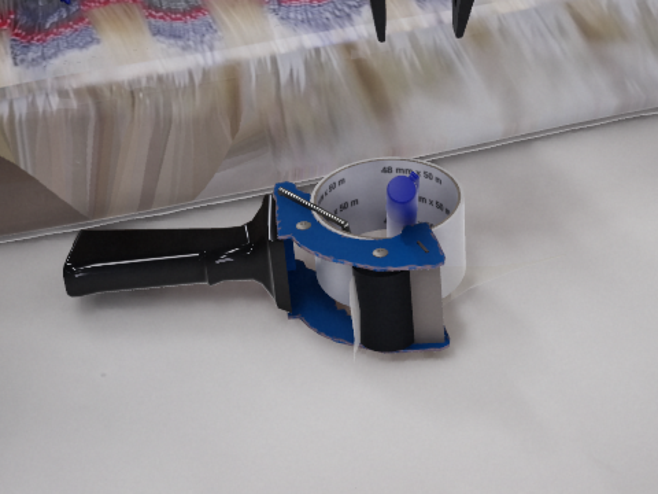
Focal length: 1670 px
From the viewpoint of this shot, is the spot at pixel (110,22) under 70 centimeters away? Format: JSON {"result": false}
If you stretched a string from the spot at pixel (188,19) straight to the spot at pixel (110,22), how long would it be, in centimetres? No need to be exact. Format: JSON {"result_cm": 5}
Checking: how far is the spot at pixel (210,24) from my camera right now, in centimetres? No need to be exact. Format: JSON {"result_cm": 101}
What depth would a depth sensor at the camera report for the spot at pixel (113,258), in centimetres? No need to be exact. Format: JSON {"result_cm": 93}
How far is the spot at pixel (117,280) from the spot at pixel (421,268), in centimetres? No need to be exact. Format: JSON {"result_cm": 18}
